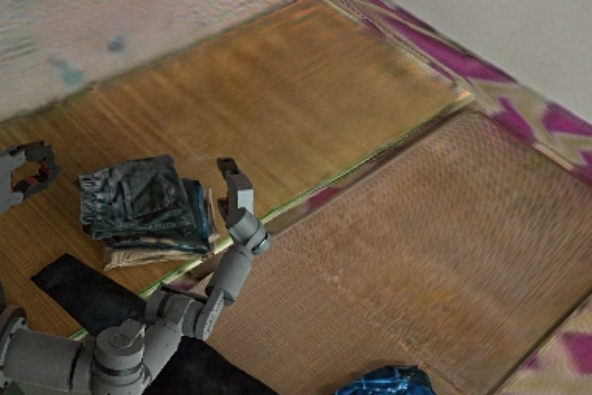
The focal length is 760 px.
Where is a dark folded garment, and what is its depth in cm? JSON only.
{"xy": [199, 243], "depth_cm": 220.6}
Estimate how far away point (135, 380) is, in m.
1.357
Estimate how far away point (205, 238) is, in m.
2.211
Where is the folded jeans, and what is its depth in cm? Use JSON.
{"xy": [149, 202], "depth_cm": 223.0}
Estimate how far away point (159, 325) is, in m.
1.571
